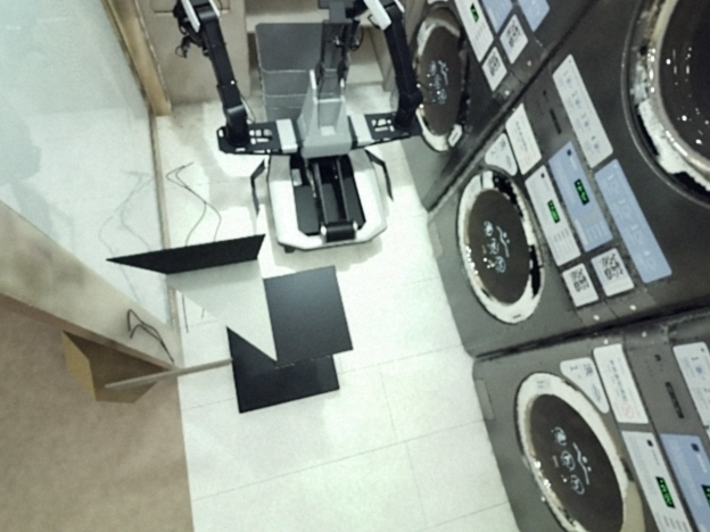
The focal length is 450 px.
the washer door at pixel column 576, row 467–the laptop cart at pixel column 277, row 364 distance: 3.3 ft
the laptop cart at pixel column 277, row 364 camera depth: 3.9 ft
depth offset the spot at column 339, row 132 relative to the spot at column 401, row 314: -1.3 ft
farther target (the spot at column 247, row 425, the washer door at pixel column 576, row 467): the spot at column 247, row 425
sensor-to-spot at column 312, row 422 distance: 6.2 ft
